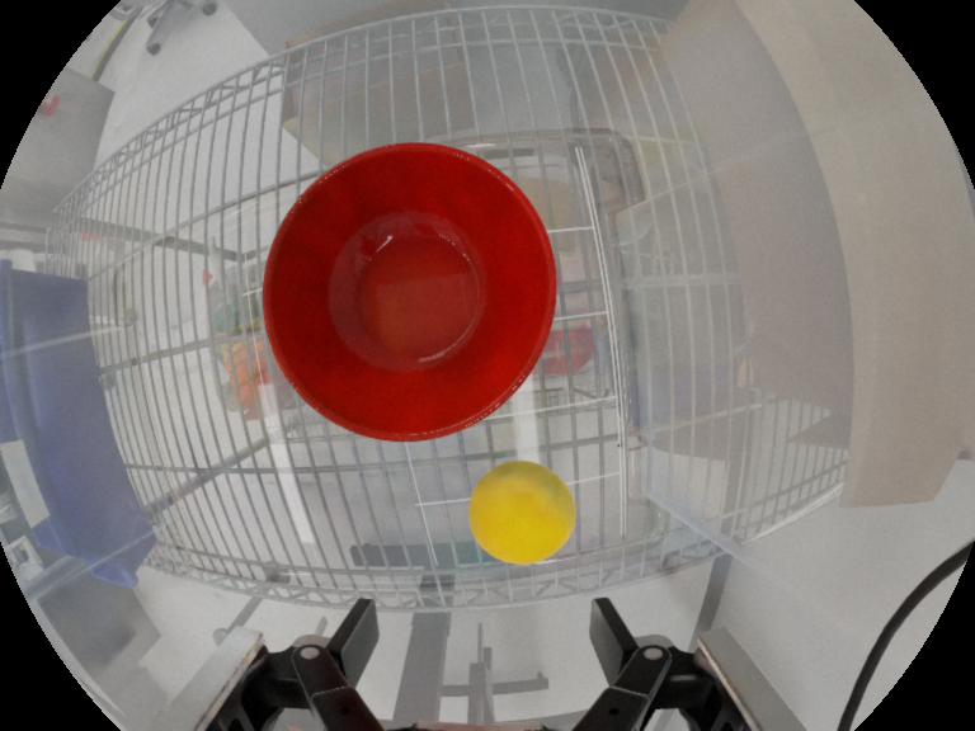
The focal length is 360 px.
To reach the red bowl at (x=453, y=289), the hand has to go left.
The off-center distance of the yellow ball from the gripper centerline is 1.0 cm to the right.
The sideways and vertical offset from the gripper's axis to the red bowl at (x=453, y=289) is 1.9 cm to the left and 15.8 cm up.
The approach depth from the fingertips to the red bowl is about 8.1 cm.
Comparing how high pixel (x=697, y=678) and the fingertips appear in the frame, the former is lower.
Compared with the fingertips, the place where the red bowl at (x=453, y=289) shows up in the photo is higher.
